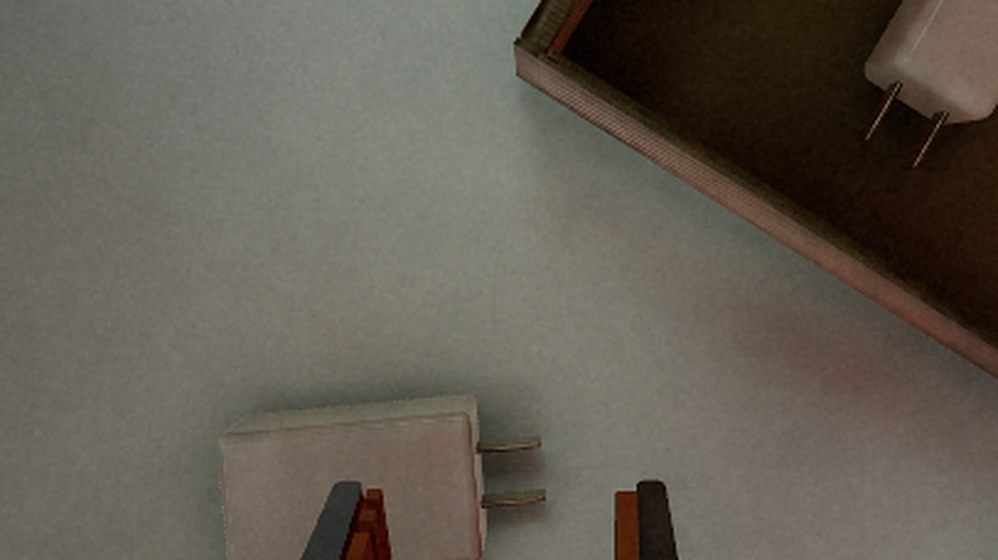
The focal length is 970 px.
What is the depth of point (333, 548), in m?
0.12
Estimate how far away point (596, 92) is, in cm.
17.7
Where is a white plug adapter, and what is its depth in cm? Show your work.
Location: (959, 30)
Opposite edges: (883, 32), (997, 100)
Span in pixels = √((997 - 883)² + (100 - 32)²) = 133 px
Actual span ≈ 3.1 cm
Distance = focal length · actual span / span in pixels = 970 · 3.1 / 133 = 22.6 cm
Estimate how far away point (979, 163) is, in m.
0.24
